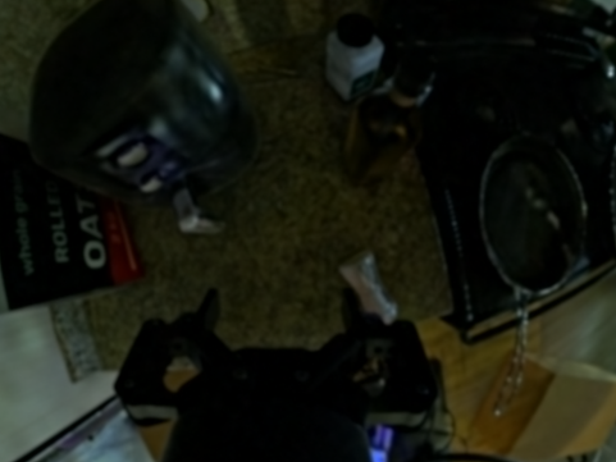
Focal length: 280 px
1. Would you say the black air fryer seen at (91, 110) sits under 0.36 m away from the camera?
yes
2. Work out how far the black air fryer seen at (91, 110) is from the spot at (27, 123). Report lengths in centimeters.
12.9
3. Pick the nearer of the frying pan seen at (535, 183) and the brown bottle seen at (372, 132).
brown bottle
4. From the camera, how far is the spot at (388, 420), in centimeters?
10.0
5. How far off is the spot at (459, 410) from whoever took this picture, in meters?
1.304
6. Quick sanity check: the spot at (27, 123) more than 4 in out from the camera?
yes
